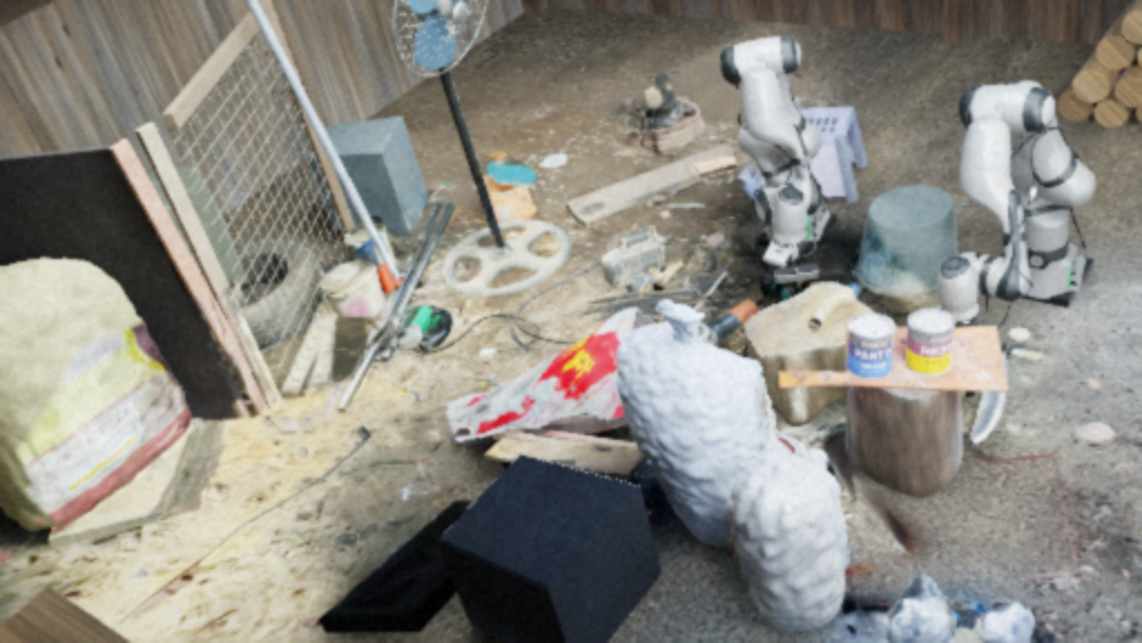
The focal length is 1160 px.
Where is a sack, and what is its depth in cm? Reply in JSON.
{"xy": [721, 432], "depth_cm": 242.0}
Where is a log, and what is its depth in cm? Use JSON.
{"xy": [906, 432], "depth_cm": 252.9}
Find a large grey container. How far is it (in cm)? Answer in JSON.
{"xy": [891, 244], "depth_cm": 319.9}
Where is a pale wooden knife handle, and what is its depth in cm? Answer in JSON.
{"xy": [837, 298], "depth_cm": 293.5}
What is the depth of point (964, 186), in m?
2.70
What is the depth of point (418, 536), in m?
2.79
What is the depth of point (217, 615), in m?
2.78
